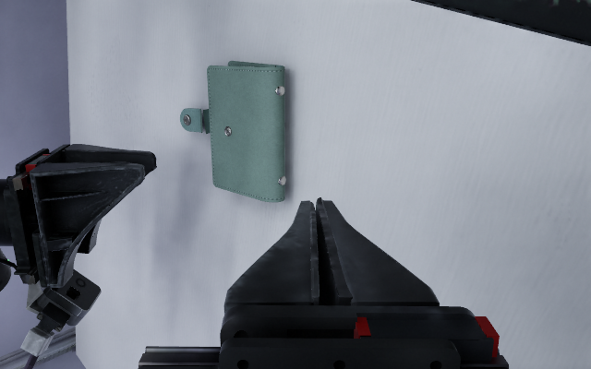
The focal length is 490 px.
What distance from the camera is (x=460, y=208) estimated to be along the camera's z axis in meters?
0.299

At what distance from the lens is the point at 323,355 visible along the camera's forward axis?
0.102 m

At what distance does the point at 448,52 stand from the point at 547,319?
0.527ft

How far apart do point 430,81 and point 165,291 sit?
425 mm

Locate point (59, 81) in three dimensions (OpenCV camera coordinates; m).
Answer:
(-0.351, -0.153, 0.736)

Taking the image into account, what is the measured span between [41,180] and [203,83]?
0.163 meters

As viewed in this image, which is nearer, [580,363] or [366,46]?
[580,363]

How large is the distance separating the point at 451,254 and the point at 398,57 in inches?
5.01

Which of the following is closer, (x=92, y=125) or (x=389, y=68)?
(x=389, y=68)

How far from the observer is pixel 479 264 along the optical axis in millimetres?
298

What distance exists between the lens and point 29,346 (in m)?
0.427

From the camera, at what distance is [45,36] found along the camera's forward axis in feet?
2.286

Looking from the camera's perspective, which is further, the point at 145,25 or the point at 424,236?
the point at 145,25

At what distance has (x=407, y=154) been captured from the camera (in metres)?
0.318

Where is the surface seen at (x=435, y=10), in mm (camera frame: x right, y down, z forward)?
(81, -100, 285)

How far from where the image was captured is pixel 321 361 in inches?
4.01

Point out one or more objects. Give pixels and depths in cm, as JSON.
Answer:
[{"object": "card holder", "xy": [254, 169], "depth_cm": 39.6}]

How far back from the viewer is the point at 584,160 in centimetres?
24.6
